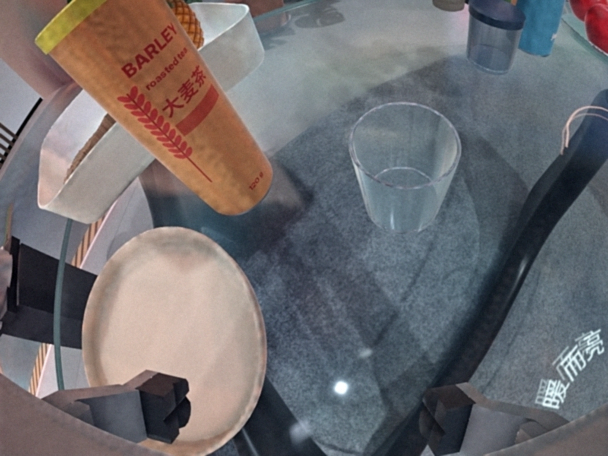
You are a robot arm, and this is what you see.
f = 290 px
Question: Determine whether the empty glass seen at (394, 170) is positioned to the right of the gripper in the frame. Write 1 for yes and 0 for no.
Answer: 1

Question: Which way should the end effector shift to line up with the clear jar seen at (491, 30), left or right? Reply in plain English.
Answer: To line up with the clear jar seen at (491, 30), the gripper must shift right.

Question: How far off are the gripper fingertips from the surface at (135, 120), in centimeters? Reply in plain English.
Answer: Straight-line range from the fingertips to the surface at (135, 120): 15.7 centimeters.

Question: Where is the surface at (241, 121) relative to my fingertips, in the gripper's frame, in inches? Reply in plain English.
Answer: Measured from the fingertips in the end effector's frame, the surface at (241, 121) lies 1.9 inches to the left, 5.6 inches up and 3.9 inches forward.

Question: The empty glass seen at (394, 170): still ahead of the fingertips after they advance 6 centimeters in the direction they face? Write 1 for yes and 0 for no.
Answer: 1

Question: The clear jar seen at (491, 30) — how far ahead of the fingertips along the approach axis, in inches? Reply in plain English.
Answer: Measured along the approach axis, the fingertips are short of the clear jar seen at (491, 30) by 3.6 inches.

